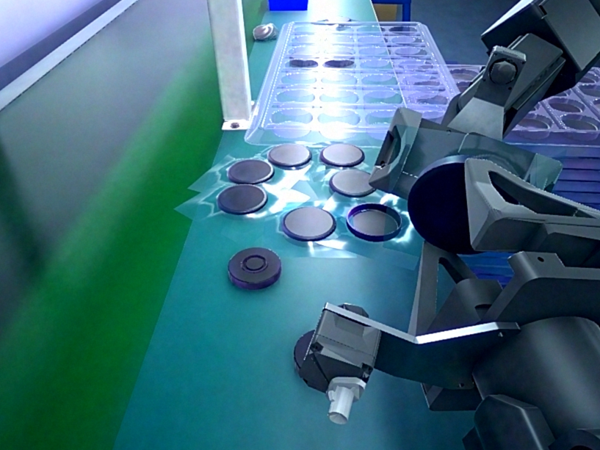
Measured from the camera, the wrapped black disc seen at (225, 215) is 57.9cm away.
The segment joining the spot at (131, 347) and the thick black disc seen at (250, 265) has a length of 13.6cm.
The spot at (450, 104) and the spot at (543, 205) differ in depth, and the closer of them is the spot at (543, 205).
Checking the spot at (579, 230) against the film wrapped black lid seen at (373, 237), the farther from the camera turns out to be the film wrapped black lid seen at (373, 237).
